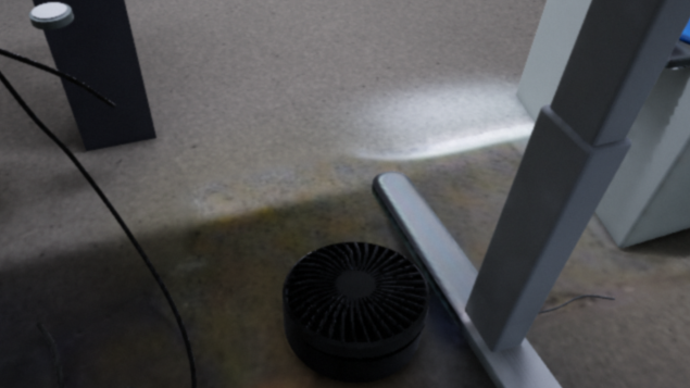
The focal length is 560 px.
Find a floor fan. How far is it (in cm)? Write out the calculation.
Position in the image: (325, 299)
Edges: (283, 313), (428, 313)
Size in the image = 428 - 283 = 145 px
Physical size: about 19.6 cm
Depth = focal length * physical size / size in the image = 560 * 19.6 / 145 = 75.7 cm
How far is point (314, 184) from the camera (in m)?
1.055
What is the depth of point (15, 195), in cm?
103.5
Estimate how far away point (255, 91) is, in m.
1.264
